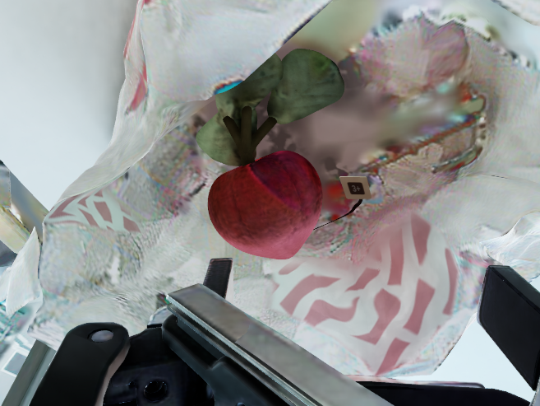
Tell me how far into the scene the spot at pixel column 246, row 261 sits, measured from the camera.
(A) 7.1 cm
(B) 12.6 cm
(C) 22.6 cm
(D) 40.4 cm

(D) 40.4 cm

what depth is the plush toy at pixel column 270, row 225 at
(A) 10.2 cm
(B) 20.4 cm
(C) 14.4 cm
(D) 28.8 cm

(D) 28.8 cm

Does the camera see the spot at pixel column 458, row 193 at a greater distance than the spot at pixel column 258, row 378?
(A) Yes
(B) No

(A) Yes

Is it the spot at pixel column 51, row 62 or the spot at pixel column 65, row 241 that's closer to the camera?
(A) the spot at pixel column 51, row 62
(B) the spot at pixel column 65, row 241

(B) the spot at pixel column 65, row 241

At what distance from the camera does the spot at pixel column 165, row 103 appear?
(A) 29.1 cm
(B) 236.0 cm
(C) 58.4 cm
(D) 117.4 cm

(A) 29.1 cm

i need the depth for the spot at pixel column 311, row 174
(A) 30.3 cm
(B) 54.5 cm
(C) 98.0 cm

(A) 30.3 cm

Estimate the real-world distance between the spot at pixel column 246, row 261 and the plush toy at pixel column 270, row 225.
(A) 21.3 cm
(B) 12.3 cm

(B) 12.3 cm

